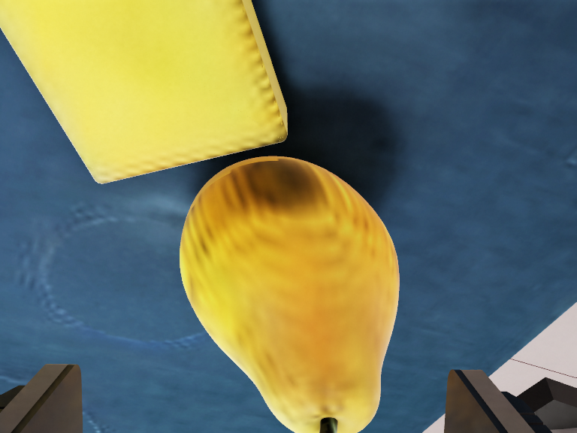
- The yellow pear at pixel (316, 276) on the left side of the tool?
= Nope
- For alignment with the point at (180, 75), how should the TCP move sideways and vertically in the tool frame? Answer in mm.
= left 26 and up 80
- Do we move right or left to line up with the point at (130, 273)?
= left
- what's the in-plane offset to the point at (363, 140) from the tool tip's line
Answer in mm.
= right 36 and up 59
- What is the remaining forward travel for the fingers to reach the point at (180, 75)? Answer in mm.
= 54
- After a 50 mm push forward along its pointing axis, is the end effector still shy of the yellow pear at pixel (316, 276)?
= Nope
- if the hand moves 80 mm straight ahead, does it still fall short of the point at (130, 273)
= Yep
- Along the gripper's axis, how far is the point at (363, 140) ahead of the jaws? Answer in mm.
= 92
